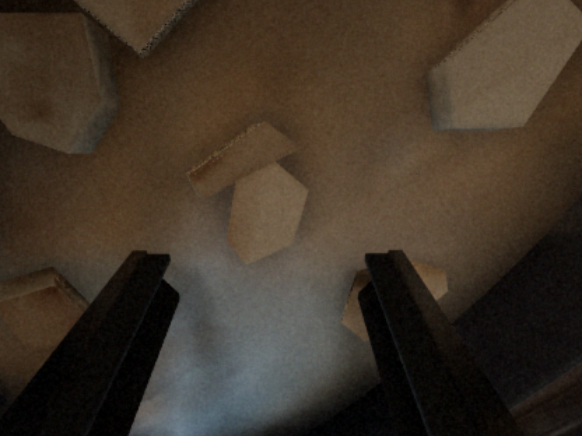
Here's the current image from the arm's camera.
Tell me the distance from the viewpoint to the spot at pixel (31, 31).
=> 0.067 metres from the camera.
Along the viewing direction, how far away is the spot at pixel (558, 4)?
=> Estimated at 0.081 metres.
distance camera the spot at pixel (42, 134)
=> It's about 0.079 metres away.
How far apart, point to point, are the spot at pixel (547, 20) and the flat hexagonal slab near (253, 206)?
=> About 0.096 metres apart.
How far away does the flat hexagonal slab near (253, 206) sit from the point where this was shot?
=> The camera is 0.100 metres from the flat hexagonal slab near (253, 206).
